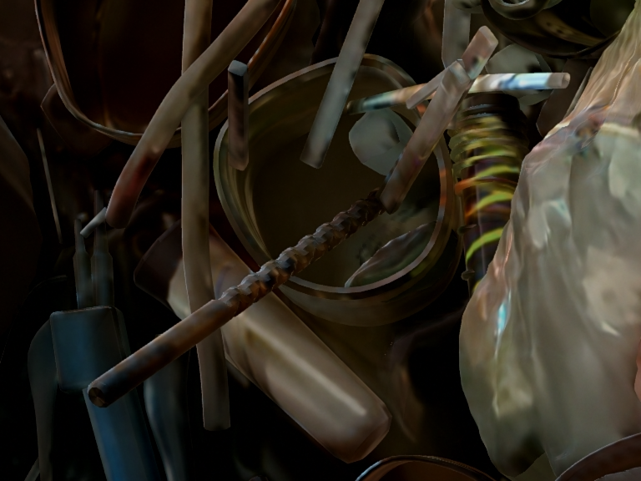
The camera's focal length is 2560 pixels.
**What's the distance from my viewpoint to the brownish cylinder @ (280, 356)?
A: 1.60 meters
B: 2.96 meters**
A

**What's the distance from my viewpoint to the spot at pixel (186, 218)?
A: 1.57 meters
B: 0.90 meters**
A

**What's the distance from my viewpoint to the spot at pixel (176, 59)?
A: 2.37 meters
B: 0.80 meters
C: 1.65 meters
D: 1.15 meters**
C

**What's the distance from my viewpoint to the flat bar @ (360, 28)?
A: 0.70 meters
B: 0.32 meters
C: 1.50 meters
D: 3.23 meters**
C

